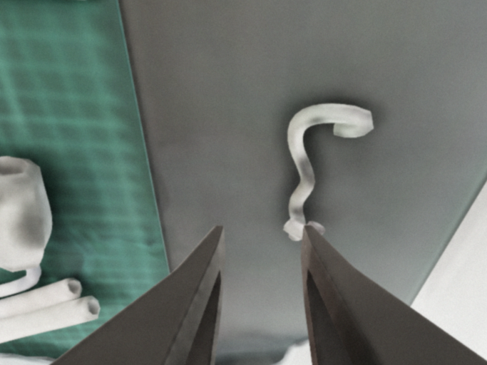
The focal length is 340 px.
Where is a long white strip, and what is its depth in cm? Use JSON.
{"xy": [43, 302], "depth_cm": 17.3}
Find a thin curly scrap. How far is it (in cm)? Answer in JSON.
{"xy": [348, 124], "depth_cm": 12.0}
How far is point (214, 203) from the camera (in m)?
0.15
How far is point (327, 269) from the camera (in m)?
0.08
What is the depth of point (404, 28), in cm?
10.9
